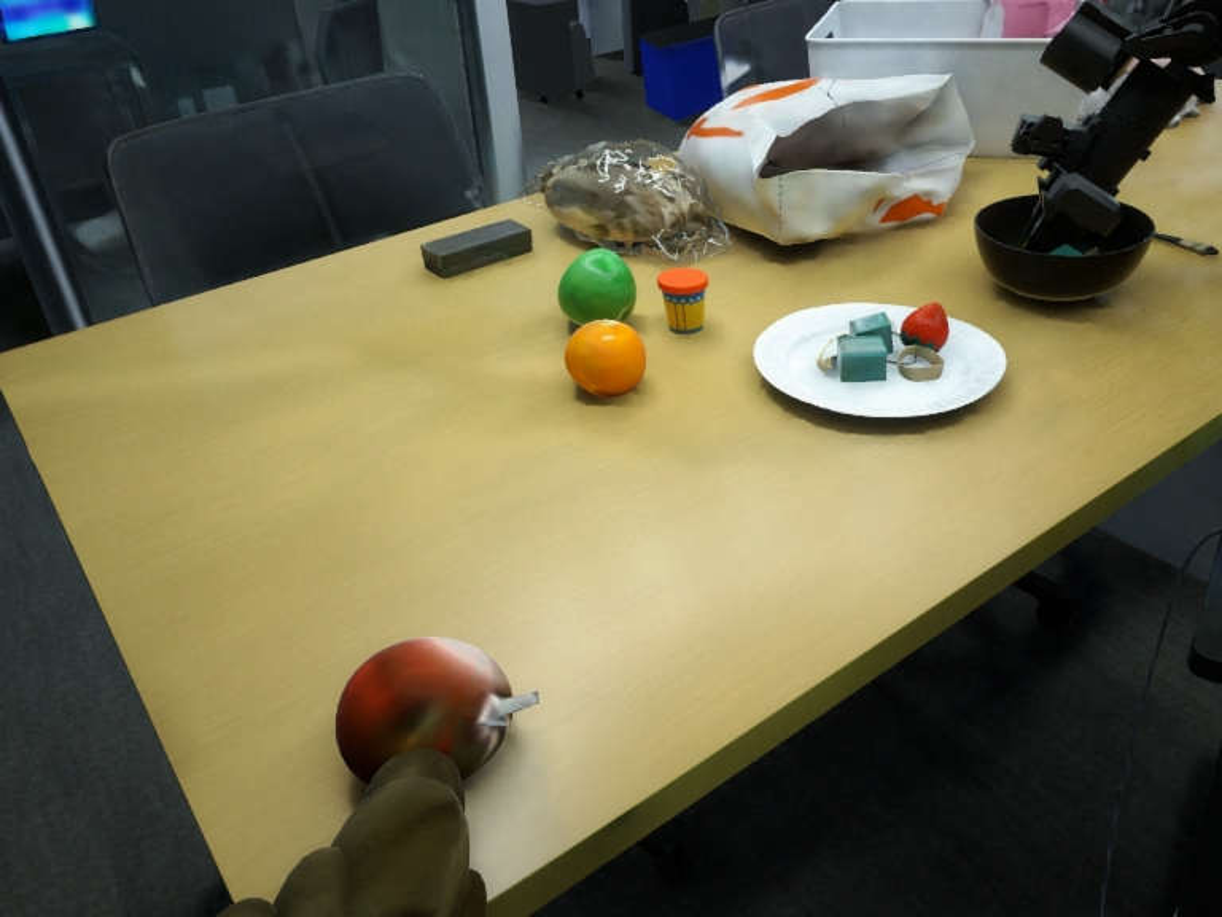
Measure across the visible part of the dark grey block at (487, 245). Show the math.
Actual size ≈ 13.4 cm
Edge pixels: (425, 263), (531, 233)
Size in pixels = sqrt((531 - 425)^2 + (263 - 233)^2) = 110 px
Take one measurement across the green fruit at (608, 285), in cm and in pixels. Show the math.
Actual size ≈ 8.1 cm
Edge pixels: (557, 289), (636, 283)
Size in pixels = sqrt((636 - 557)^2 + (289 - 283)^2) = 79 px
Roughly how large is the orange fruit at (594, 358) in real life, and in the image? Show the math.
Actual size ≈ 7.3 cm
Edge pixels: (565, 358), (645, 358)
Size in pixels = 645 - 565 = 80 px
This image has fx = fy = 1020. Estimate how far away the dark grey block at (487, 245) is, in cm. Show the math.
Distance = focal length * actual size / size in pixels = 1020 * 13.4 / 110 = 124.3 cm
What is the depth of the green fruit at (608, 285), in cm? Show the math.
Distance = focal length * actual size / size in pixels = 1020 * 8.1 / 79 = 104.6 cm
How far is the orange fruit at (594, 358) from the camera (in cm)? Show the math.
Distance = focal length * actual size / size in pixels = 1020 * 7.3 / 80 = 93.1 cm
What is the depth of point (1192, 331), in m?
0.970
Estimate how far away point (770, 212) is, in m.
1.135
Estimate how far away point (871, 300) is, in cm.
107.8
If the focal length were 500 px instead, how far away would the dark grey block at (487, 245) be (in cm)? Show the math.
Distance = focal length * actual size / size in pixels = 500 * 13.4 / 110 = 60.9 cm
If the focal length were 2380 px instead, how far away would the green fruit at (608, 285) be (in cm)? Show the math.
Distance = focal length * actual size / size in pixels = 2380 * 8.1 / 79 = 244.0 cm
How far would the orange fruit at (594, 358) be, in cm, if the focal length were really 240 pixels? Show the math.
Distance = focal length * actual size / size in pixels = 240 * 7.3 / 80 = 21.9 cm
